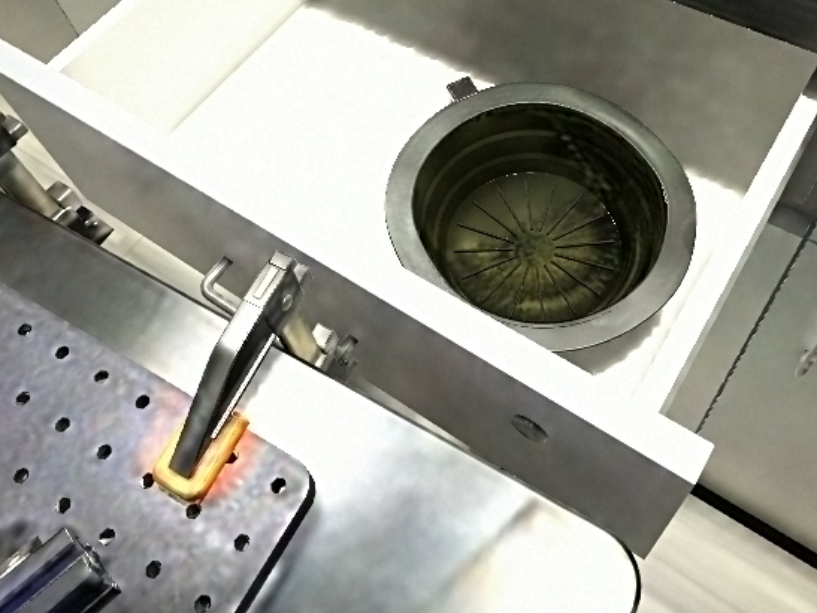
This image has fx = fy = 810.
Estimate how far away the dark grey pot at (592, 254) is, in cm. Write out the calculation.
Actual size ≈ 19.1 cm
Edge pixels: (414, 131), (680, 283)
Size in the image = √((680 − 414)² + (283 − 131)²) = 306 px
Distance from the camera = focal length × actual size / size in the image = 810 × 19.1 / 306 = 50.6 cm
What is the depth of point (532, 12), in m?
0.68
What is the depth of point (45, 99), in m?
0.47
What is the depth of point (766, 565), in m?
1.00
